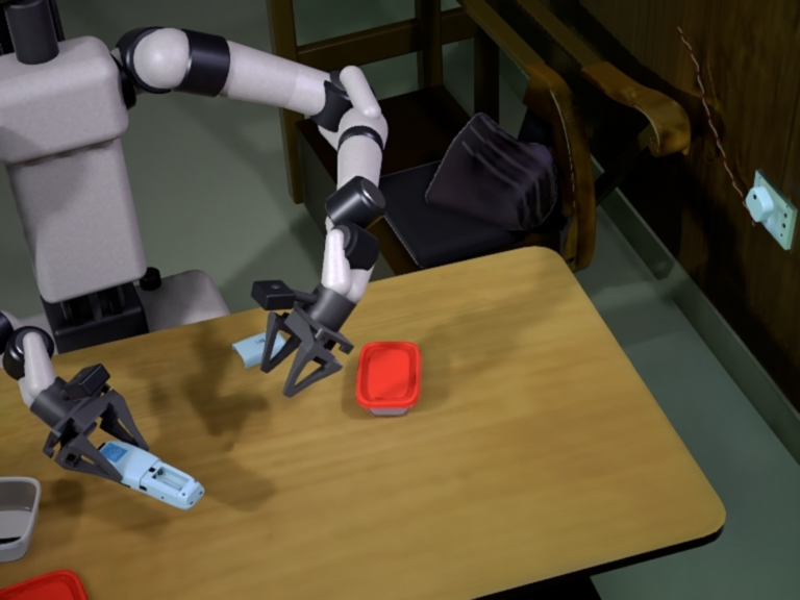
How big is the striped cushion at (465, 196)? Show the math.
Actual span ≈ 31.8 cm
Opposite edges: (400, 240), (544, 145)
Span in the image = √((544 − 400)² + (240 − 145)²) = 173 px
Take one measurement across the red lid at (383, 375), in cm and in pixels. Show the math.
Actual span ≈ 8.7 cm
Opposite edges: (357, 375), (420, 375)
Span in the image = 420 − 357 = 63 px
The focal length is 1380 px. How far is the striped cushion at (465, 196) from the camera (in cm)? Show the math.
Distance from the camera = focal length × actual span ÷ span in the image = 1380 × 31.8 ÷ 173 = 253.7 cm
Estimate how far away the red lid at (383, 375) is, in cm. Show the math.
Distance from the camera = focal length × actual span ÷ span in the image = 1380 × 8.7 ÷ 63 = 190.6 cm
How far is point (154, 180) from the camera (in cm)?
315.3
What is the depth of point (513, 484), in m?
1.800
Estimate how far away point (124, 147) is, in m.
3.263
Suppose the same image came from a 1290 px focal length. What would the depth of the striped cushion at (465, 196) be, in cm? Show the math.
Distance from the camera = focal length × actual span ÷ span in the image = 1290 × 31.8 ÷ 173 = 237.1 cm
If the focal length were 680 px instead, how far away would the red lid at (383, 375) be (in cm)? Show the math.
Distance from the camera = focal length × actual span ÷ span in the image = 680 × 8.7 ÷ 63 = 93.9 cm
